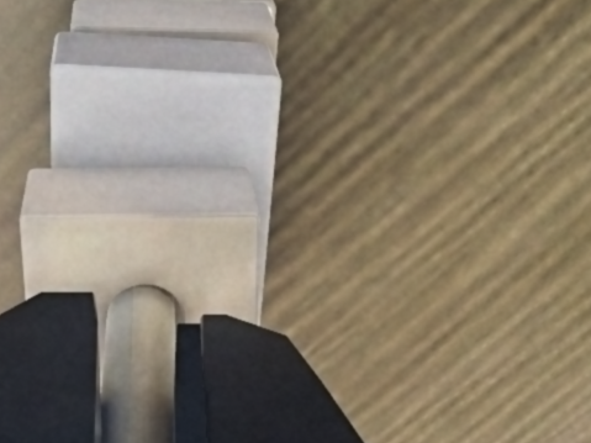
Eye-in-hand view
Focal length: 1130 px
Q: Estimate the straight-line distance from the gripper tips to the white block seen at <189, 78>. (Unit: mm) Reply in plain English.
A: The straight-line distance between the gripper tips and the white block seen at <189, 78> is 44 mm.
